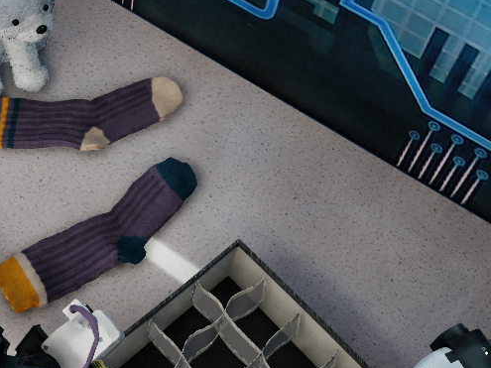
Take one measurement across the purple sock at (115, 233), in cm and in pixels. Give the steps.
Actual size ≈ 32.0 cm
Edge pixels: (9, 301), (196, 182)
Size in the image = √((196 − 9)² + (301 − 182)²) = 222 px
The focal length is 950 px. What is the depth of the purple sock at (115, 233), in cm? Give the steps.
Distance = focal length × actual size / size in the image = 950 × 32.0 / 222 = 136.9 cm
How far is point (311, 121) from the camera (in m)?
1.494
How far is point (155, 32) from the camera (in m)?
1.563
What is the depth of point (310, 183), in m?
1.430
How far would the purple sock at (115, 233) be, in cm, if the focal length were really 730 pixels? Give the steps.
Distance = focal length × actual size / size in the image = 730 × 32.0 / 222 = 105.2 cm
